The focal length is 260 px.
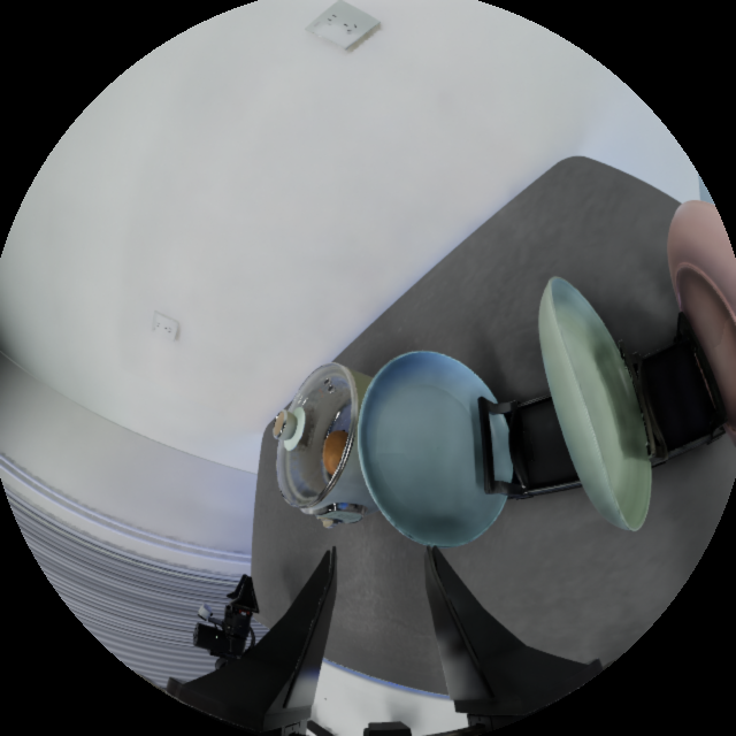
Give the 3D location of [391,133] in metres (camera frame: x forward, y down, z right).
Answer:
(0.333, -0.409, 0.041)

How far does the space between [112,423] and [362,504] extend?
165.0cm

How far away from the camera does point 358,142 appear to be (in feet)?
1.127

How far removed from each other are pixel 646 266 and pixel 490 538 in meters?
0.399

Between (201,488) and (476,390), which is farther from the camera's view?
(201,488)

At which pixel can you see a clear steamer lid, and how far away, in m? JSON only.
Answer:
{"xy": [322, 416], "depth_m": 0.347}

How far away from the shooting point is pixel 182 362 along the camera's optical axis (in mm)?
719

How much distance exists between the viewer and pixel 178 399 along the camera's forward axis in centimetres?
87.0

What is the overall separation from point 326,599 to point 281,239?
1.842 feet

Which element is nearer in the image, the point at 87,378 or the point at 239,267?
the point at 239,267

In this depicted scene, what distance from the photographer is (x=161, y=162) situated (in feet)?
0.953

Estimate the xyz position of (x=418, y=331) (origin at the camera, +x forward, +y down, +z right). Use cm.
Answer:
(51.0, -7.1, 9.8)

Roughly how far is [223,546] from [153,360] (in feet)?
3.762

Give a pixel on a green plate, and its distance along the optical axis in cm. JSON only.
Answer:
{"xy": [579, 393], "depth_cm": 8.9}

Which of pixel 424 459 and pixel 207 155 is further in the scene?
pixel 207 155

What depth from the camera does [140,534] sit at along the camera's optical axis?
0.830m

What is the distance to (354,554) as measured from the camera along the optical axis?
1.288 feet

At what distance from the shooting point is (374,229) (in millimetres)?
482

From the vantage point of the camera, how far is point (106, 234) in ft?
1.163

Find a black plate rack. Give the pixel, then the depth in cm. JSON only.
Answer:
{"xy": [659, 392], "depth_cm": 14.7}
